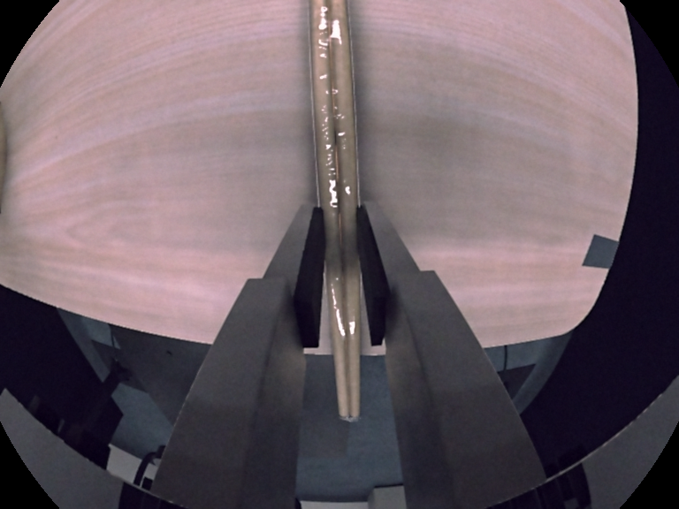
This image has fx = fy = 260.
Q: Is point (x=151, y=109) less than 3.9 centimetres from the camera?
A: nope
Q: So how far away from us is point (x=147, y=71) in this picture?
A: approximately 6.7 centimetres
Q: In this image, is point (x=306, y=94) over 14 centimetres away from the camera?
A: nope
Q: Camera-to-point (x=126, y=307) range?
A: approximately 11.4 centimetres
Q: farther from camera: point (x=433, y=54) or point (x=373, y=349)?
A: point (x=373, y=349)
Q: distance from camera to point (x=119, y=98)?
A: approximately 7.0 centimetres
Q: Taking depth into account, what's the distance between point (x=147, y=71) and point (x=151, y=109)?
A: approximately 1.8 centimetres
